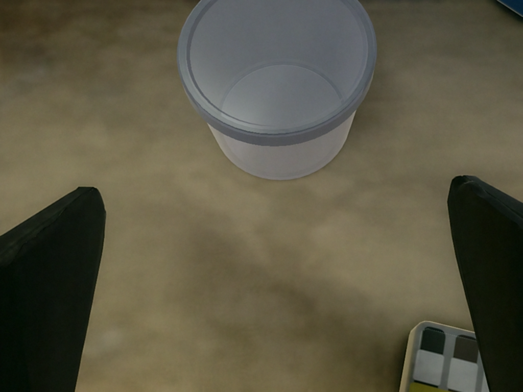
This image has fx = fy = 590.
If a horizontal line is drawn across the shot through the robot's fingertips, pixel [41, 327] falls below it.
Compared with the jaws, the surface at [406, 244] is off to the right.
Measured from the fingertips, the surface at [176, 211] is 8.1 centimetres away.
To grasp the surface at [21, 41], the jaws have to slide left.
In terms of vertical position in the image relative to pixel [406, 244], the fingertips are further up.
